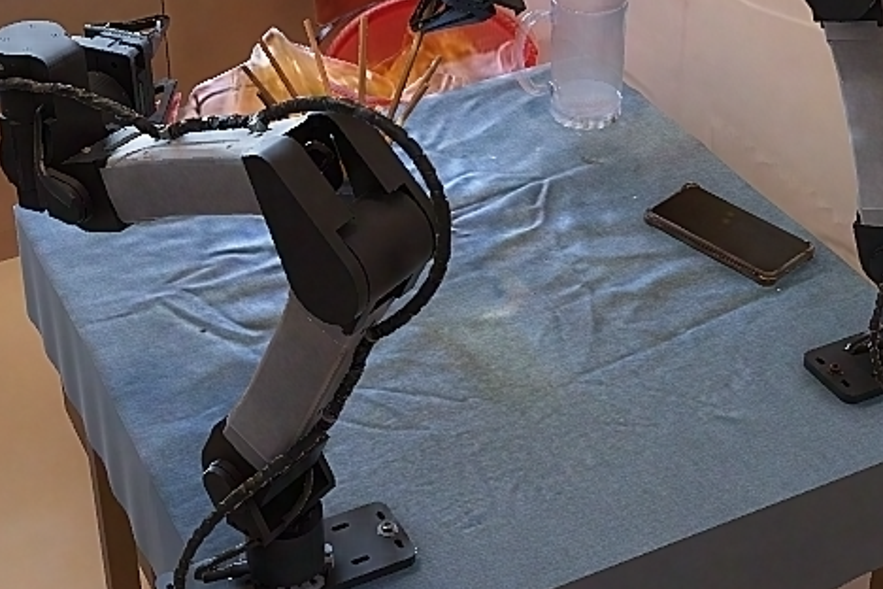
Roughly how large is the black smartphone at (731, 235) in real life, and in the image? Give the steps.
Real size: about 15.9 cm
Endpoints: (662, 200), (796, 269)
Size in the image = sqrt((796 - 662)^2 + (269 - 200)^2) = 151 px
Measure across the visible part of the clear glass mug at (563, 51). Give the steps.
Real size: about 12.3 cm
Endpoints: (513, 47), (624, 56)
Size in the image = sqrt((624 - 513)^2 + (56 - 47)^2) = 111 px
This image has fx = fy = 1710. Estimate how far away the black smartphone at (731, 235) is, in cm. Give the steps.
Distance from the camera = focal length * real size / size in the image = 1710 * 15.9 / 151 = 180.1 cm
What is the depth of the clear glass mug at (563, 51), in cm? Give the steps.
Distance from the camera = focal length * real size / size in the image = 1710 * 12.3 / 111 = 189.5 cm
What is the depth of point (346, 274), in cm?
107.6
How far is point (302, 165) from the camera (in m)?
1.093
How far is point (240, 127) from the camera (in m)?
1.156
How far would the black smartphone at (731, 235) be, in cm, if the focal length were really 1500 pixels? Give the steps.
Distance from the camera = focal length * real size / size in the image = 1500 * 15.9 / 151 = 157.9 cm
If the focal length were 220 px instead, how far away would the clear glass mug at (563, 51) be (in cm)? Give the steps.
Distance from the camera = focal length * real size / size in the image = 220 * 12.3 / 111 = 24.4 cm
